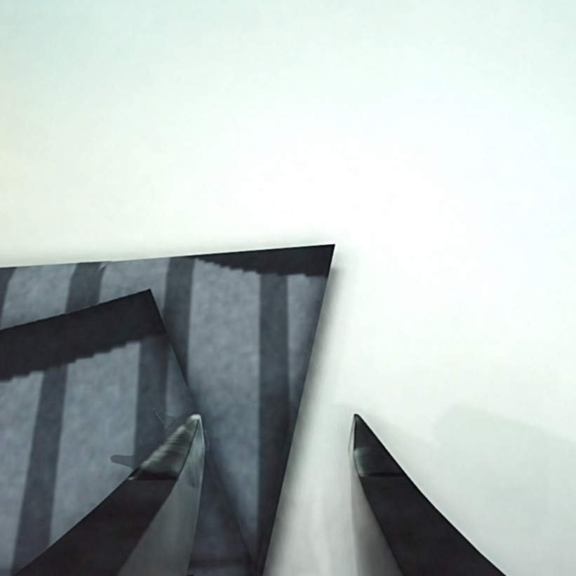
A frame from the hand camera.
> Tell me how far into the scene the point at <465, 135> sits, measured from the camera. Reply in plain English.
0.163 m, roughly.
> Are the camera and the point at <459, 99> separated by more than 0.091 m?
Yes
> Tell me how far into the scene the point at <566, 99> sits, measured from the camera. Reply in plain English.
About 0.162 m from the camera.
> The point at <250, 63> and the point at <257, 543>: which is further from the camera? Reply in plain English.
the point at <250, 63>
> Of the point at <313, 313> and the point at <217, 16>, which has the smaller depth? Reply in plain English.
The closer one is the point at <313, 313>.
